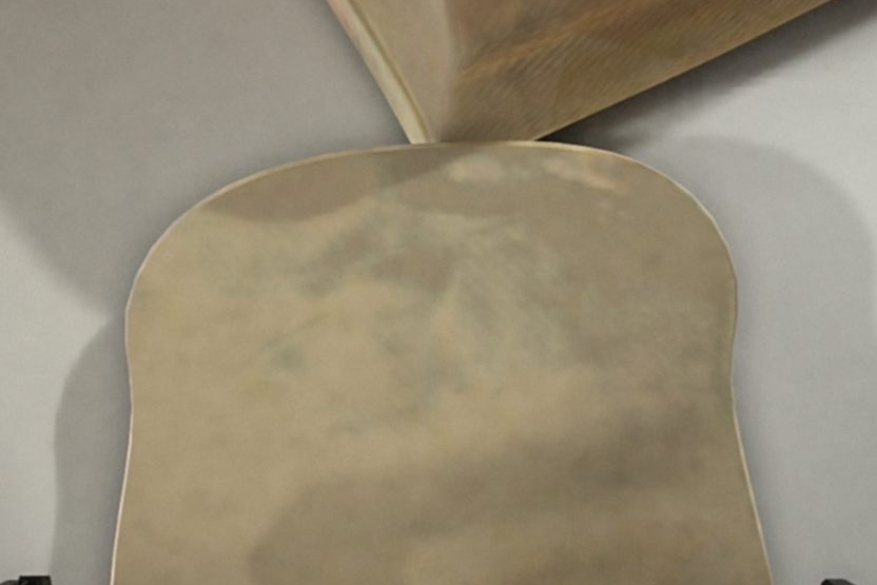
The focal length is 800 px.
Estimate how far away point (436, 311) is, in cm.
13.0
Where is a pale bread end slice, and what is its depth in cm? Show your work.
Position in the image: (412, 372)
Opposite edges: (128, 448), (740, 442)
Apparent span = √((740 - 128)² + (448 - 442)²) = 612 px
Actual span ≈ 9.4 cm
Depth = focal length × actual span / apparent span = 800 × 9.4 / 612 = 12.3 cm
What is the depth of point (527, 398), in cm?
12.5
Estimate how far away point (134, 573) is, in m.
0.118
